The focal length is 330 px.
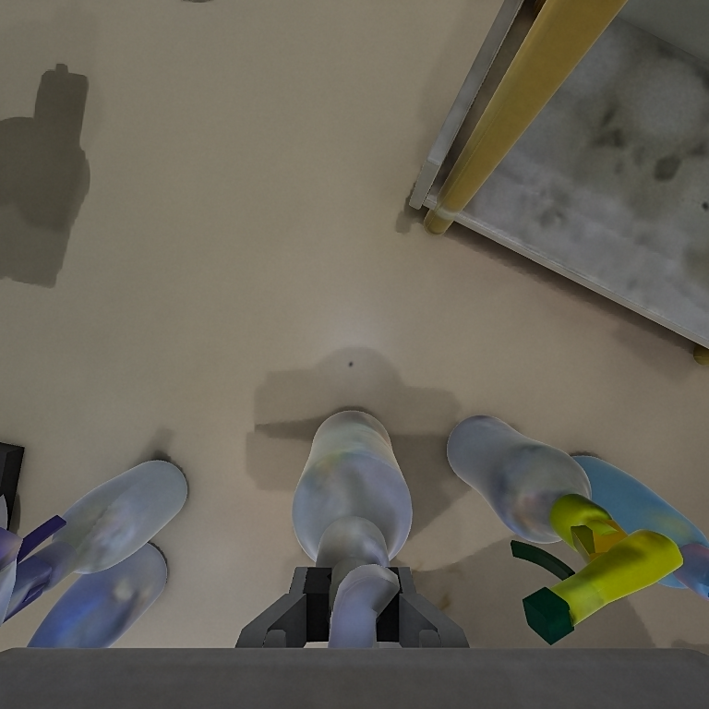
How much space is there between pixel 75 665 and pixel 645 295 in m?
0.432

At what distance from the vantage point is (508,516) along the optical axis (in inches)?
9.67

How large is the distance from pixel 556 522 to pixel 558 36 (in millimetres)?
255

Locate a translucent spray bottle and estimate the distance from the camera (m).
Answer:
(476, 442), 0.314 m

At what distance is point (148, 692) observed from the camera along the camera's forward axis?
7.5 cm

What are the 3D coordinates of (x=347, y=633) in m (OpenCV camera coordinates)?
(-0.002, 0.083, 0.098)

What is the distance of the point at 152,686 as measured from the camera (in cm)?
7.6

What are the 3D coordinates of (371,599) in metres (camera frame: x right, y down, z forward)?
(0.005, 0.076, 0.103)

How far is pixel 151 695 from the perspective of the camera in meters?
0.074

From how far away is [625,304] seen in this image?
12.61 inches

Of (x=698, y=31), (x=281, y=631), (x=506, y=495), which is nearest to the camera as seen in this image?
(x=281, y=631)

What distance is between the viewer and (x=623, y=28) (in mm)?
307

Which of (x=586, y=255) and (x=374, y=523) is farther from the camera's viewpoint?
(x=586, y=255)

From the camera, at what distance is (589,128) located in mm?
308

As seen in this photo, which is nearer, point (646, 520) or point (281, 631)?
point (281, 631)

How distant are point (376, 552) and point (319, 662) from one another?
2.32 inches

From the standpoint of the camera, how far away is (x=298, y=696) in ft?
0.244
